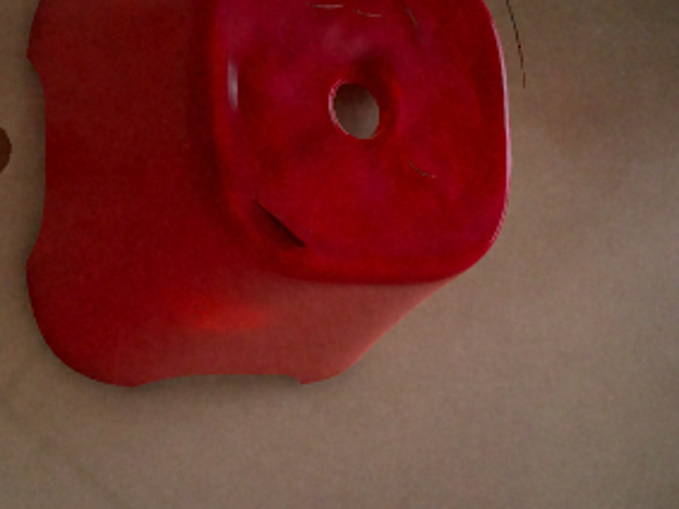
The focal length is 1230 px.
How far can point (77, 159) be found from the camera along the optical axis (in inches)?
29.29

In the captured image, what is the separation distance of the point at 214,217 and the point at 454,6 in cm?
19.6

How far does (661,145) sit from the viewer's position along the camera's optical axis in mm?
1059

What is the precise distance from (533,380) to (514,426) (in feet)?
0.13

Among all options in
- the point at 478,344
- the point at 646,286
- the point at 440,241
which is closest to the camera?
the point at 440,241

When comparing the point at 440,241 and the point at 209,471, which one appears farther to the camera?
the point at 209,471

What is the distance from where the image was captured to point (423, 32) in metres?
0.70

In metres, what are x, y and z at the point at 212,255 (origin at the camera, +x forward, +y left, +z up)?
(0.650, 0.067, -0.001)

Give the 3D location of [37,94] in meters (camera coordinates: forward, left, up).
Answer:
(0.814, 0.199, 0.105)

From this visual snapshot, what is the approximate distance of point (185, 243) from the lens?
65.8 cm

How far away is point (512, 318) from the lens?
96.4 cm

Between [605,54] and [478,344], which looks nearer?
[478,344]

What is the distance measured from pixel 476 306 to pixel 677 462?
0.23 metres

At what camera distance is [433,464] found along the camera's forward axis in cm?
91.5

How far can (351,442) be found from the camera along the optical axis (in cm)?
88.6

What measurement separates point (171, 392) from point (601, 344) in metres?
0.37

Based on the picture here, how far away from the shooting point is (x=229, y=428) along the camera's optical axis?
0.84m
